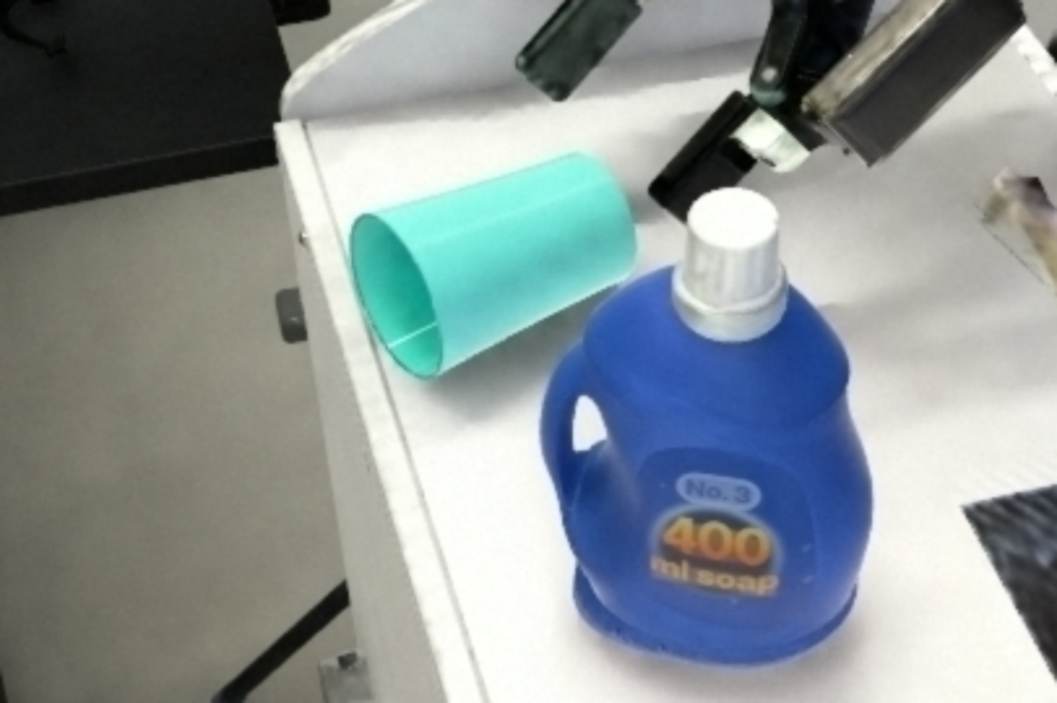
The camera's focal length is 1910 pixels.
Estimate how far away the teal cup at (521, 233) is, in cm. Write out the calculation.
Physical size ≈ 8.1 cm
Opposite edges: (364, 312), (619, 185)
Size in pixels = sqrt((619 - 364)^2 + (312 - 185)^2) = 285 px
Distance from the camera = focal length * physical size / size in pixels = 1910 * 8.1 / 285 = 54.3 cm
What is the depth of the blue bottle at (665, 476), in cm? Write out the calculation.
Physical size ≈ 7.5 cm
Opposite edges: (557, 498), (861, 437)
Size in pixels = sqrt((861 - 557)^2 + (498 - 437)^2) = 310 px
Distance from the camera = focal length * physical size / size in pixels = 1910 * 7.5 / 310 = 46.2 cm
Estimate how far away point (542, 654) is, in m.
0.461
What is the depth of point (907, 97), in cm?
49.5
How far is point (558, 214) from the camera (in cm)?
52.2
